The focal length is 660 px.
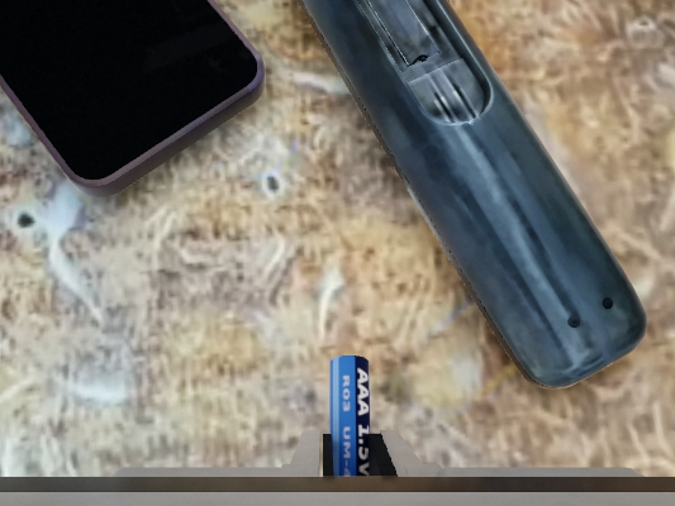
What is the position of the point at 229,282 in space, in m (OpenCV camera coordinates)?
(-0.036, 0.010, 0.218)

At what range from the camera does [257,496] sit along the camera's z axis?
0.210ft

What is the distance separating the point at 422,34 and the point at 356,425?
137mm

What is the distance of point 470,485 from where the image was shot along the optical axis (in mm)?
68

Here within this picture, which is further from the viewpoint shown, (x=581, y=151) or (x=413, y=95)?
(x=581, y=151)

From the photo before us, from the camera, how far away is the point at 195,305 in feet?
0.71

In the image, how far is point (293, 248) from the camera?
22.3 centimetres

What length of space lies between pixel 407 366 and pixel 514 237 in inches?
2.11

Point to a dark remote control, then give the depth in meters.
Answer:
(512,234), 0.202 meters

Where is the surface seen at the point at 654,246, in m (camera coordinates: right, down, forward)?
(0.110, -0.002, 0.232)

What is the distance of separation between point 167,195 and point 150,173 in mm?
10

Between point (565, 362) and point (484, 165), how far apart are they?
0.07 meters

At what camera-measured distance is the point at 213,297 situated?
8.52 inches

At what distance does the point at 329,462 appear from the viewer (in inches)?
5.31

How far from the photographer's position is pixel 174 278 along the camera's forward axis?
0.713 ft

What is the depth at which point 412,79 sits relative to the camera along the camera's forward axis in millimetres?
220

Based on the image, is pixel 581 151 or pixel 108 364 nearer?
pixel 108 364
